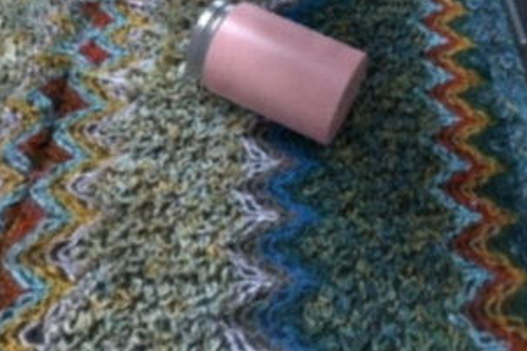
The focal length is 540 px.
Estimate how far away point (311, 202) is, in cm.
34.7
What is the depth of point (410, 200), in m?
0.360
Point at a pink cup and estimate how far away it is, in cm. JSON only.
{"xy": [260, 42], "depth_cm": 33.6}
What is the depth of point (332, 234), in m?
0.335
